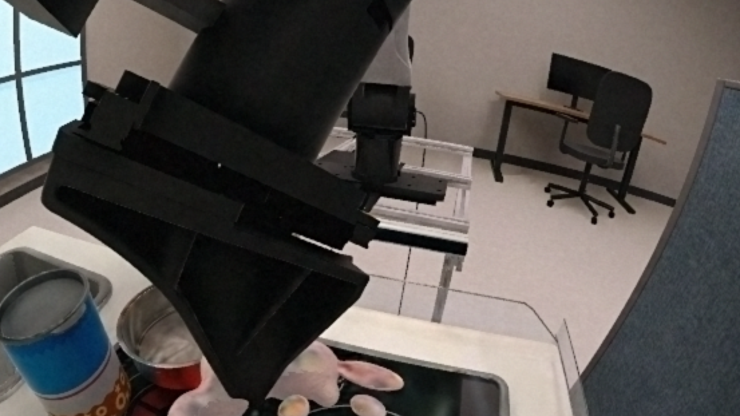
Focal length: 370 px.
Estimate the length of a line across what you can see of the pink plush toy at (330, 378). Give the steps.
True span ≈ 2.8 cm
Endpoints: (318, 341), (338, 399)
Span in pixels = √((338 − 318)² + (399 − 341)²) = 61 px
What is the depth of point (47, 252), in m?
0.315
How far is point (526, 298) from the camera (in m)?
1.515
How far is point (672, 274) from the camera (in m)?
0.306
